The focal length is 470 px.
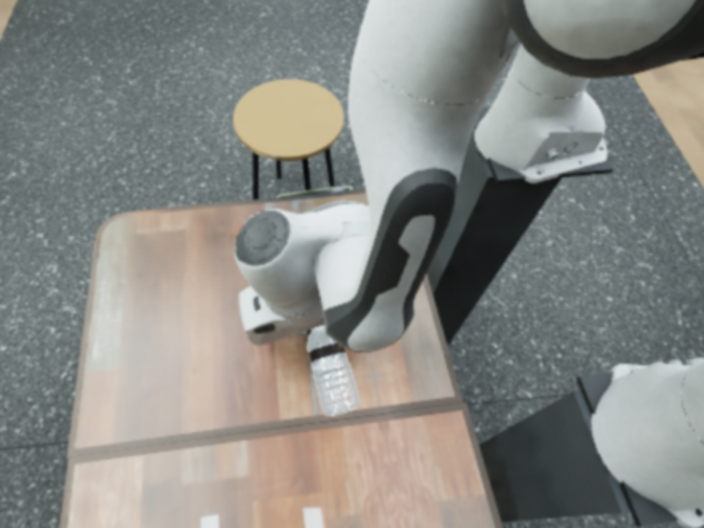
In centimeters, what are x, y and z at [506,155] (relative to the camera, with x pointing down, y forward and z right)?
(-17.9, 77.9, 25.3)

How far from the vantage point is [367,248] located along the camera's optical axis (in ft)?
1.393

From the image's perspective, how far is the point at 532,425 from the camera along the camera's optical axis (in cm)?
73.1

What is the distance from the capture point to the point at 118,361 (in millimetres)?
734

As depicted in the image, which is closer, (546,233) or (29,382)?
(29,382)

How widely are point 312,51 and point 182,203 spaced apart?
1.039m

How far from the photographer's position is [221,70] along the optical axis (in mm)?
2132

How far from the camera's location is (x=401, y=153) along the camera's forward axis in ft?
1.174

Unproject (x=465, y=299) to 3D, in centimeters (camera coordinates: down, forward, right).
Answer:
(9.1, 122.2, 29.2)

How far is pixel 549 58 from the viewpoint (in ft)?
0.741

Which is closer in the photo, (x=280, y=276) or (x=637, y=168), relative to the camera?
(x=280, y=276)

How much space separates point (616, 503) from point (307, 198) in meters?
0.679

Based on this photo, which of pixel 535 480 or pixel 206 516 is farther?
pixel 535 480

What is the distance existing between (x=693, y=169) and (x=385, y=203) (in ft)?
7.063

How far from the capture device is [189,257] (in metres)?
0.839

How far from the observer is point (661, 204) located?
6.144ft

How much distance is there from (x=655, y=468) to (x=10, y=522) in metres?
1.472
